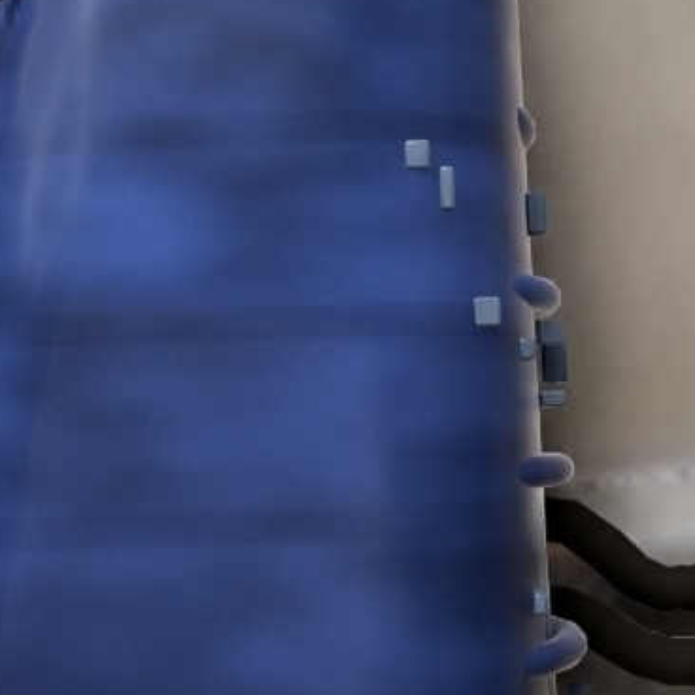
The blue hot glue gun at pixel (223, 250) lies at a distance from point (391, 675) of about 1 inch.
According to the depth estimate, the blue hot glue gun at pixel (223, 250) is 3 inches from the camera.
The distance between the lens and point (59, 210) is 3 inches.
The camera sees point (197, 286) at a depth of 3 inches.
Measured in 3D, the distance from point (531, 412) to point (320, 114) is 1 inch.
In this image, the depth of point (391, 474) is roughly 3 inches.
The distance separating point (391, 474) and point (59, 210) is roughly 1 inch.
